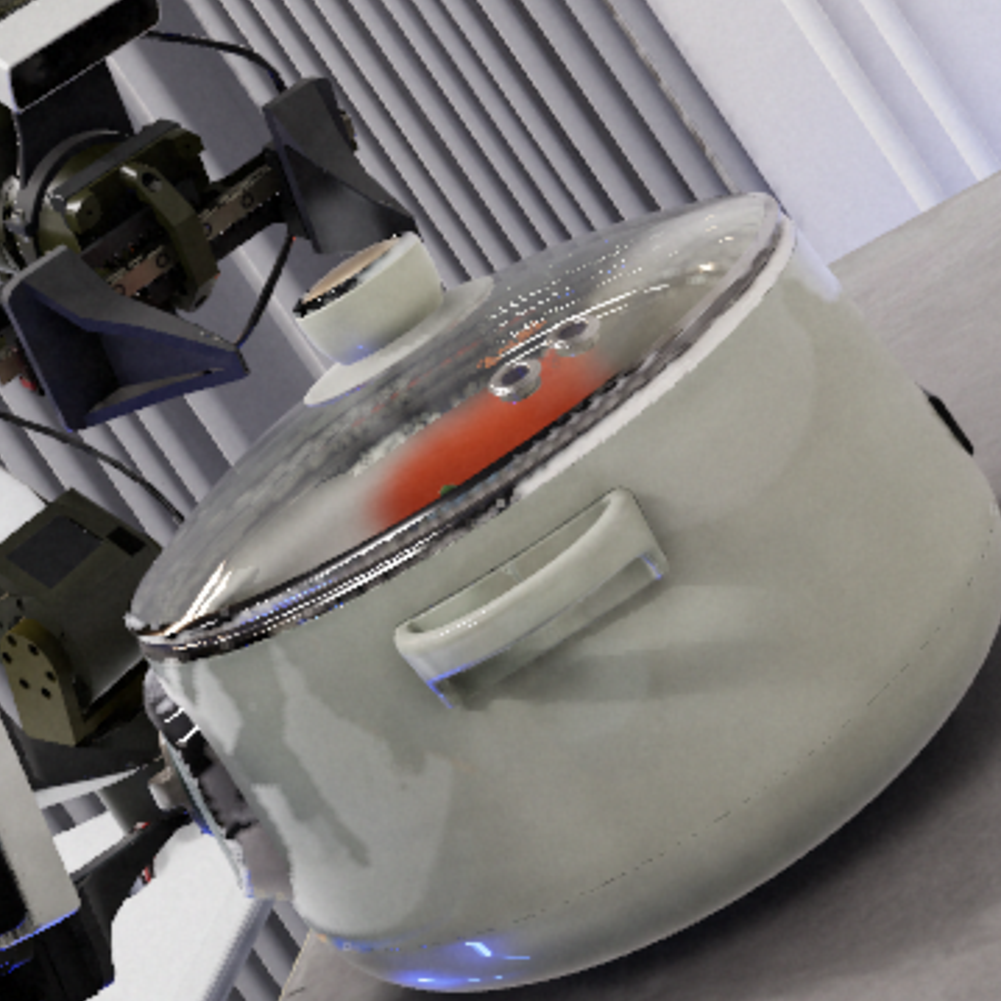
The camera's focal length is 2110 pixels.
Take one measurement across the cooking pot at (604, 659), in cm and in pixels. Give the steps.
Real size ≈ 24.7 cm
Opposite edges: (247, 897), (958, 424)
Apparent size = √((958 − 247)² + (897 − 424)²) = 854 px
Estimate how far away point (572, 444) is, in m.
0.54
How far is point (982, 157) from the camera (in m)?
1.71
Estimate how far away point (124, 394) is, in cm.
69.7
